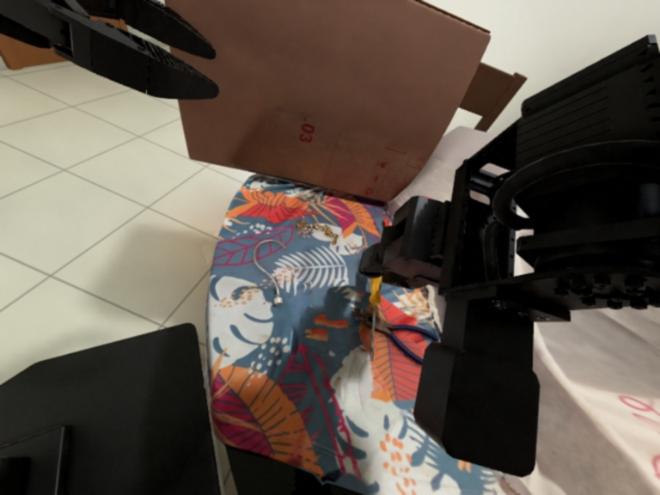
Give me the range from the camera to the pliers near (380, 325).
341 millimeters
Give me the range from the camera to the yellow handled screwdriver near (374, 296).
320 millimeters
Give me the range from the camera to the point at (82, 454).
518 millimeters
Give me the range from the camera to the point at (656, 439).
241 millimeters
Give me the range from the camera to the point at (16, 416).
525 millimeters
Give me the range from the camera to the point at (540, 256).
95 millimeters
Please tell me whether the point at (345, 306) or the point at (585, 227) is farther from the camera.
the point at (345, 306)
